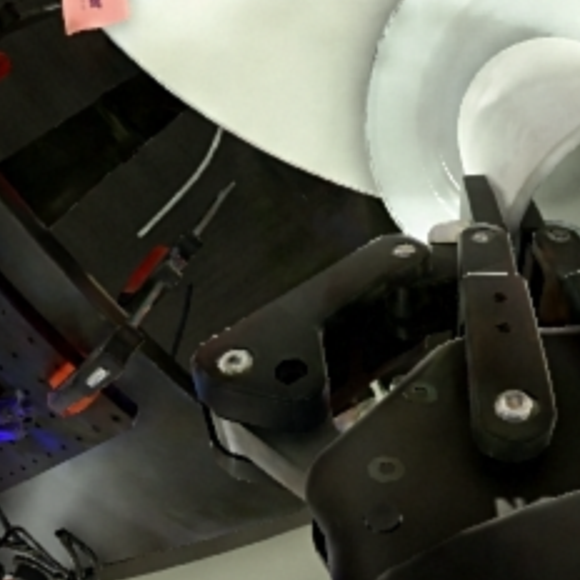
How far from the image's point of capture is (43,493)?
48.4 centimetres

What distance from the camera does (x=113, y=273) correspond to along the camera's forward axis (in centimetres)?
129.2

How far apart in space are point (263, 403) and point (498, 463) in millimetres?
36

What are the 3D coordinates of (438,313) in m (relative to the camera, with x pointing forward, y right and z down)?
(0.124, 0.033, 0.006)

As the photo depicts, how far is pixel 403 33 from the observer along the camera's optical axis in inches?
8.35

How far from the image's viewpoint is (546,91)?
141 millimetres

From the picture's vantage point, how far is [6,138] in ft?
3.749

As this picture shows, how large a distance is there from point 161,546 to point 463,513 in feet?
1.646

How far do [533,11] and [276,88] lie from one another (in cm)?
12.3

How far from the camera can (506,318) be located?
0.292ft

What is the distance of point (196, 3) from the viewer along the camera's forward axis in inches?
9.11

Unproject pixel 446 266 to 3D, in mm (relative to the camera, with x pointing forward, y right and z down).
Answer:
(121, 35, -5)

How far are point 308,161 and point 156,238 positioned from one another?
995 millimetres

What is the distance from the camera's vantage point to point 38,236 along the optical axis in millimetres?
316

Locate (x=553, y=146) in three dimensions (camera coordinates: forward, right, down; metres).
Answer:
(0.118, 0.061, -0.033)

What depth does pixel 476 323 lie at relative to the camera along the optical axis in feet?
0.292

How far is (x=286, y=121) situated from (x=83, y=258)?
3.735 ft
